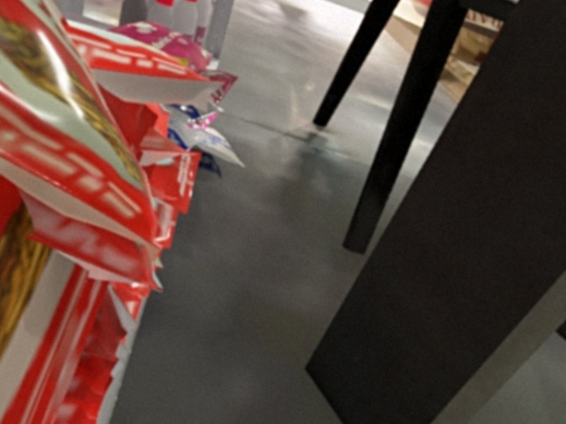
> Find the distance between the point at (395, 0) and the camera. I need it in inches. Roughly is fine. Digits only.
42
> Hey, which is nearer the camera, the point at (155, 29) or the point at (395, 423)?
point at (395, 423)
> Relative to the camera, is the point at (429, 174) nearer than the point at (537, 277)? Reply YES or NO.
NO
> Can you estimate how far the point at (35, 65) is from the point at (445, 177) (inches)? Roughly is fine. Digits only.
14
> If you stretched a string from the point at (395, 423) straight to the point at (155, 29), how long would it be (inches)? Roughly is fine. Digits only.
26
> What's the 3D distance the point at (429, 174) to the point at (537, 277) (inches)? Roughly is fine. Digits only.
5
